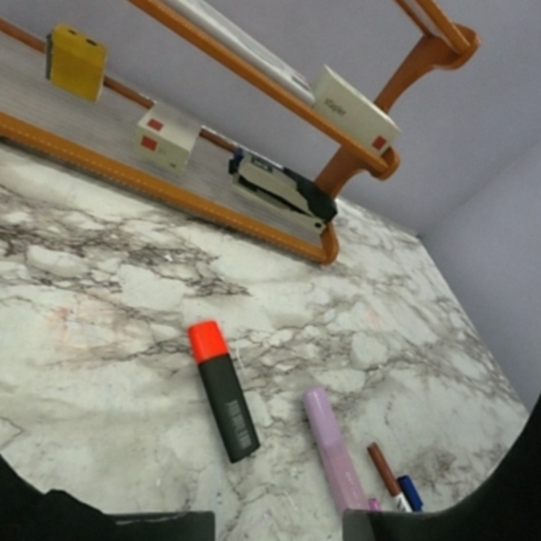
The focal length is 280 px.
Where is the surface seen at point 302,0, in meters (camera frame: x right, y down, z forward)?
(0.048, -0.392, 0.399)

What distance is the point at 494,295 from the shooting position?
61.2 cm

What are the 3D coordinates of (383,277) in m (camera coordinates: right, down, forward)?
(0.213, 0.012, 0.504)

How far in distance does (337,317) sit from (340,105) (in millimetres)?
254

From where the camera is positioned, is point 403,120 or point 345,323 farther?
point 403,120

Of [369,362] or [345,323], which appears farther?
[345,323]

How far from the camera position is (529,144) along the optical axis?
1.942 ft

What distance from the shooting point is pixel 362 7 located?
40.6 cm

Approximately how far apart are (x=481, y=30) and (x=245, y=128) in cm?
43.1

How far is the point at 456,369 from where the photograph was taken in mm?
437

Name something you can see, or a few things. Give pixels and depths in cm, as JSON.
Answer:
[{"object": "pink highlighter pen", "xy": [337, 479], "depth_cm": 21.7}, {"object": "small white box", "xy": [163, 137], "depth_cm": 31.4}]

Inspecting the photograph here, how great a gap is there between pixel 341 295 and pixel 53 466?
0.329m

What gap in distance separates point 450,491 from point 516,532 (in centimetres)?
37.1

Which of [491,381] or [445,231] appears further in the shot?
[445,231]

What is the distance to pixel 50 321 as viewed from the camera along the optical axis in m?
0.207

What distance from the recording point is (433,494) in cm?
27.1

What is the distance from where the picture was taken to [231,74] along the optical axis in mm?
466

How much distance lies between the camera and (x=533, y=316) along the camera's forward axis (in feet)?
1.771
